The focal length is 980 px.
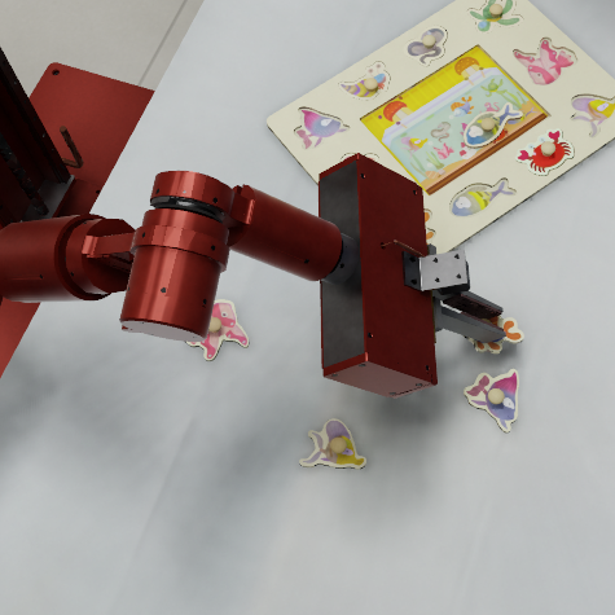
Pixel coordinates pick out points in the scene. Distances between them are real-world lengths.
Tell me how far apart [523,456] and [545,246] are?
0.639 ft

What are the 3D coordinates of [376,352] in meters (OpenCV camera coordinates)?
(0.046, 0.030, 0.658)

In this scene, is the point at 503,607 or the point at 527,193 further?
the point at 527,193

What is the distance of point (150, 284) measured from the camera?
0.573m

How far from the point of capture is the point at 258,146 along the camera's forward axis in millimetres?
945

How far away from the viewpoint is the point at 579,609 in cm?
76.2

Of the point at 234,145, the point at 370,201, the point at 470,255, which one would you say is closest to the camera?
the point at 370,201

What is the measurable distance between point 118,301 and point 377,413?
256mm

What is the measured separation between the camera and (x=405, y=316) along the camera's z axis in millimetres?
693

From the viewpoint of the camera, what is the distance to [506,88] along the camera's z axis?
0.949 metres

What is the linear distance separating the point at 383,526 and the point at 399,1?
53.8 centimetres

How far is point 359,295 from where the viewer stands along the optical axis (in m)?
0.671

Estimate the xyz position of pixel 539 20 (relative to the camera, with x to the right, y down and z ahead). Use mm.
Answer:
(235, -291, 972)

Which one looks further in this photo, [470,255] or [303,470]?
[470,255]

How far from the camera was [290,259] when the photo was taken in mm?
647

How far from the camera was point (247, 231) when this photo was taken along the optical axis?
61.7cm

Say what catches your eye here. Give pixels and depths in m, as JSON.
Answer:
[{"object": "wooden ocean puzzle board", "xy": [319, 119], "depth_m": 0.950}]

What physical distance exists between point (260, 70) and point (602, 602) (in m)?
0.582
